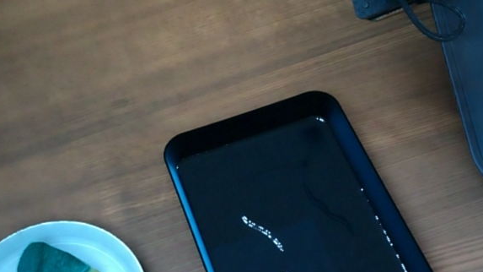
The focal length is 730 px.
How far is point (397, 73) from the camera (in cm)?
80.0
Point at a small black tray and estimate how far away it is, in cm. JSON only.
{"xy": [298, 220], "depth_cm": 70.4}
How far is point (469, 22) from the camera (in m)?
0.723
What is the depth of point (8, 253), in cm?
72.0
